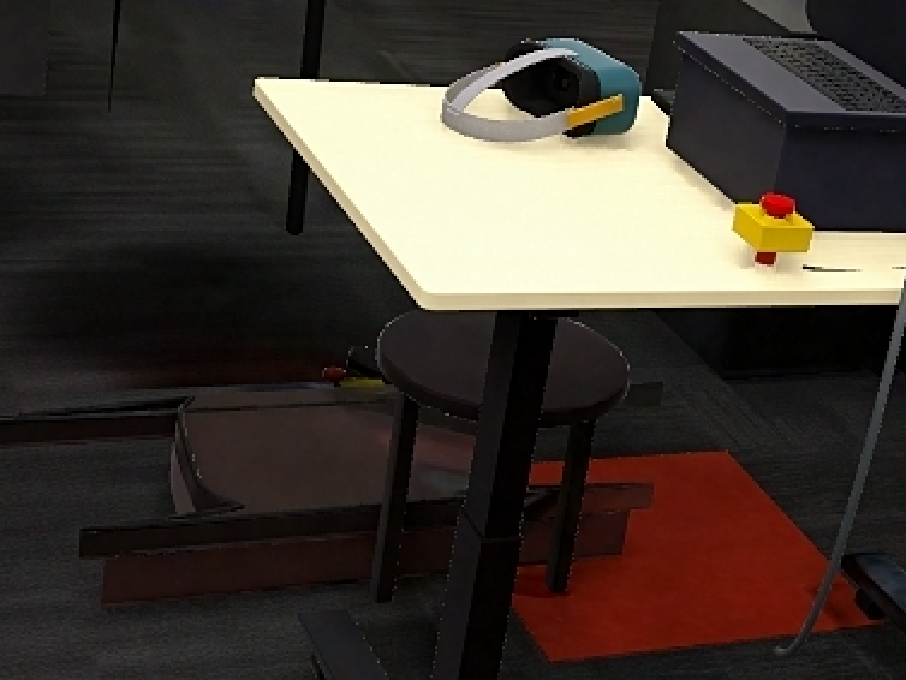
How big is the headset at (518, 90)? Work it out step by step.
Physical size ≈ 25.6 cm
Edges: (445, 95), (641, 84)
Apparent size = √((641 − 445)² + (95 − 84)²) = 196 px
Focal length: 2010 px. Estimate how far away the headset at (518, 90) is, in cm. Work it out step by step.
Depth = focal length × physical size / apparent size = 2010 × 25.6 / 196 = 262.5 cm
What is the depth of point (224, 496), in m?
3.106
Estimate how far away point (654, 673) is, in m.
3.095
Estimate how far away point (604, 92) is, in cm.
258.0
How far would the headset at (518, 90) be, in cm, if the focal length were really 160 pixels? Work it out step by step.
Depth = focal length × physical size / apparent size = 160 × 25.6 / 196 = 20.9 cm
